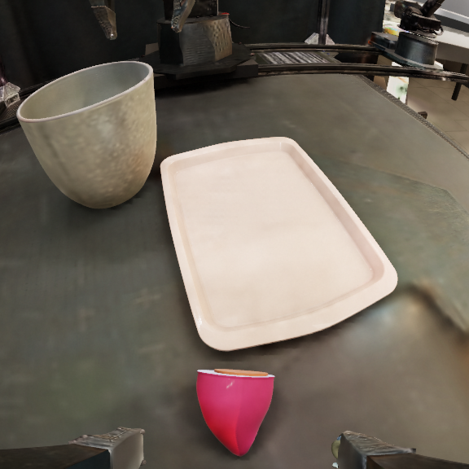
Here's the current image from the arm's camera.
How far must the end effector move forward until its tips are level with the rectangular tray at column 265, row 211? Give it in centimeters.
17.8 cm

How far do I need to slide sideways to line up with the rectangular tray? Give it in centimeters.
right by 1.1 cm

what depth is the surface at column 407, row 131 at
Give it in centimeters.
39.8 cm

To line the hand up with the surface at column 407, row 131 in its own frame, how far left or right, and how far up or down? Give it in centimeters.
right by 21.3 cm, up by 22.0 cm

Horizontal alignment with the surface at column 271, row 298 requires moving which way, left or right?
right

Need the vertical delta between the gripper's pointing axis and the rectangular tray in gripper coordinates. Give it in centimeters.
up by 9.4 cm

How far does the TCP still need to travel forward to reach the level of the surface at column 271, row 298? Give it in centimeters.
12.0 cm

